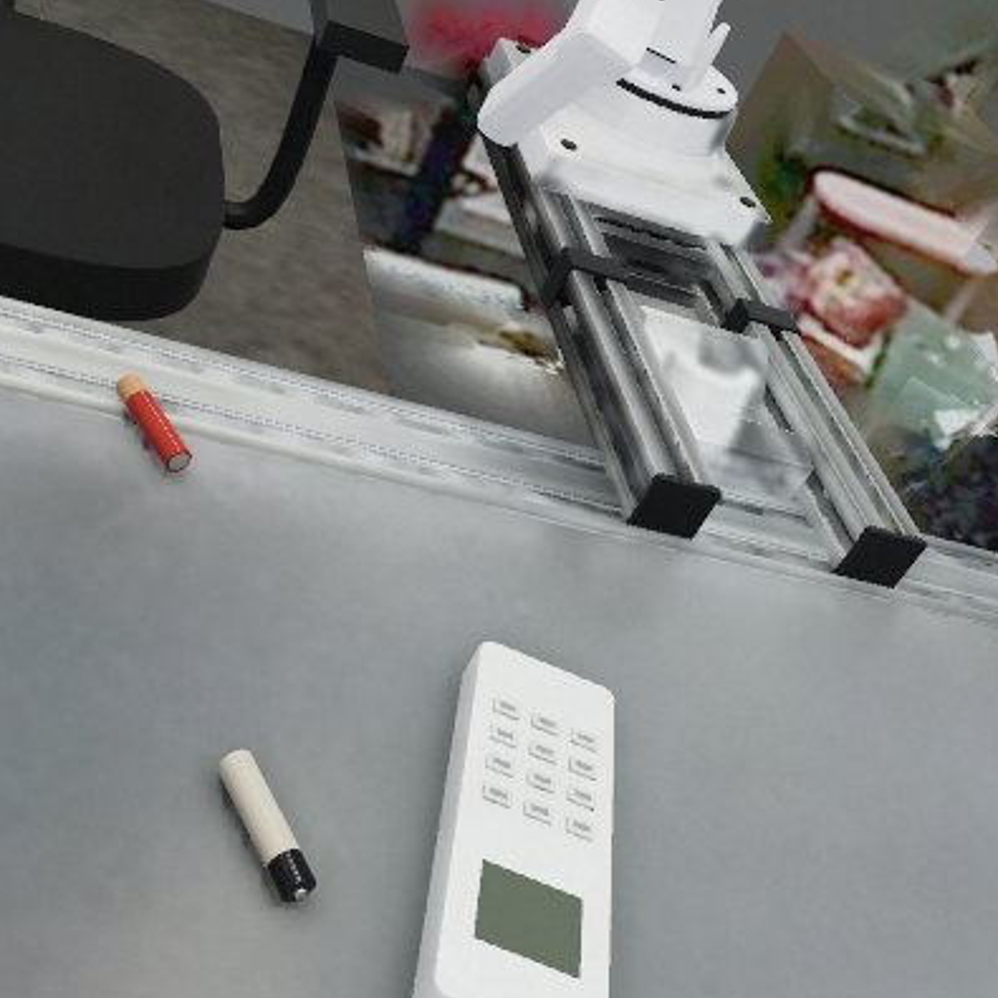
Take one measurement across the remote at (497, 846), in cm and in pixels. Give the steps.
Actual size ≈ 5.1 cm
Edges: (437, 845), (611, 848)
Size in pixels = √((611 − 437)² + (848 − 845)²) = 174 px
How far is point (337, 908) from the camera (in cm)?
37.3
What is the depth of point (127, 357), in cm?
53.5
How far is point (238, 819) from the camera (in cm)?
38.3
